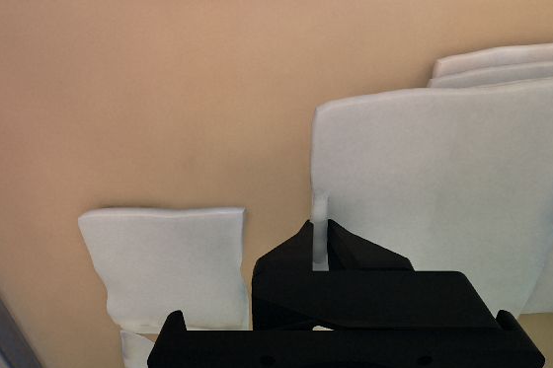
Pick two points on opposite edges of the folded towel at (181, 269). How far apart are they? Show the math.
True size: about 14.1 cm
Edge pixels: (96, 272), (239, 267)
Apparent size = sqrt((239 - 96)^2 + (272 - 267)^2) = 143 px
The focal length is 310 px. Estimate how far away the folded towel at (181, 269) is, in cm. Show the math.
Distance = focal length * true size / apparent size = 310 * 14.1 / 143 = 30.6 cm
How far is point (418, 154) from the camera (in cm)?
16.5
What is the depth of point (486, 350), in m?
0.076
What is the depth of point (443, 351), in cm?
7.6
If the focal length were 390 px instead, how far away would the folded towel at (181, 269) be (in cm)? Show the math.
Distance = focal length * true size / apparent size = 390 * 14.1 / 143 = 38.5 cm
